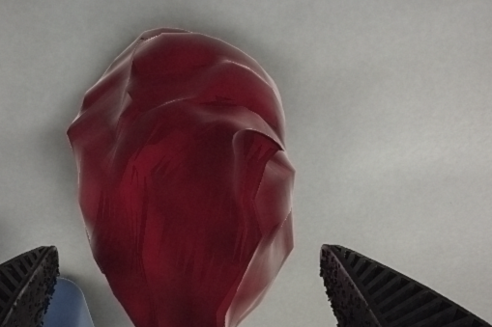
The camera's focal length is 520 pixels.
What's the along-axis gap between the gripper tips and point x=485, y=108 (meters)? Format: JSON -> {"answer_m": 0.049}
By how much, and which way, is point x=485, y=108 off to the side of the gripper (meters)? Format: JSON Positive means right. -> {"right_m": 0.121}
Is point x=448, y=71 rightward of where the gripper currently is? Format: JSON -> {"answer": true}
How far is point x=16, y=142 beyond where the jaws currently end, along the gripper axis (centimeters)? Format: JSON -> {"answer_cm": 4.9}
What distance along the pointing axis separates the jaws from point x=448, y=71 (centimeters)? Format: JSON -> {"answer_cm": 4.9}
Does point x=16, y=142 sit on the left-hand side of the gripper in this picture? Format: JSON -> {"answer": true}
